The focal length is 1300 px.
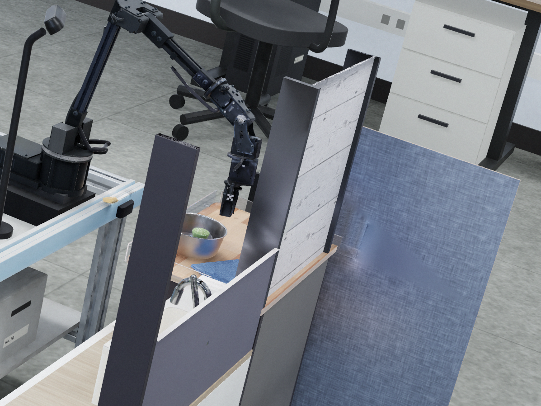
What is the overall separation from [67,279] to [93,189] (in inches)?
30.10

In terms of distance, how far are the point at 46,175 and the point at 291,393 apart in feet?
2.169

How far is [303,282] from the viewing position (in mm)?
2389

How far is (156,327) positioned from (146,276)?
7.1cm

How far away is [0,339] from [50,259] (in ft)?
3.238

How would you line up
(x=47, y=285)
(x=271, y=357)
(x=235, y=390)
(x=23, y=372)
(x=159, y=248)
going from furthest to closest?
(x=47, y=285) → (x=23, y=372) → (x=271, y=357) → (x=235, y=390) → (x=159, y=248)

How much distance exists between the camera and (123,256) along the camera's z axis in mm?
3553

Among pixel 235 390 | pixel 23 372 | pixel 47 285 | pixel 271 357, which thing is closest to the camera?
pixel 235 390

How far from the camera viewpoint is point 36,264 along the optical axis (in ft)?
11.091

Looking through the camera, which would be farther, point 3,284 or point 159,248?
point 3,284

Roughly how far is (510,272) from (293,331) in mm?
1828

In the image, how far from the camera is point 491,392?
10.831 ft

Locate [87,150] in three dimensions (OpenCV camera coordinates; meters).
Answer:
(-0.340, -0.098, 2.429)

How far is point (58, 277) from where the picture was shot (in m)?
3.337

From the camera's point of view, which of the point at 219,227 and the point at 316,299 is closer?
the point at 219,227

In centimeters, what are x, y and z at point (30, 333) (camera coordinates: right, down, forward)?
(-47.1, 25.6, 256.4)

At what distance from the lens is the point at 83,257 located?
348.9cm

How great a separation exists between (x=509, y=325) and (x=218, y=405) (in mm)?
1764

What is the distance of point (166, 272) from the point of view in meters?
1.706

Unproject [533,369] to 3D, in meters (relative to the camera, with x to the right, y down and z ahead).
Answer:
(0.706, 0.446, 3.490)

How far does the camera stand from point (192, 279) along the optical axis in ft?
6.276

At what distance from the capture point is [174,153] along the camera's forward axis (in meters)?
1.659

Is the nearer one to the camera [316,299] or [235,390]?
[235,390]
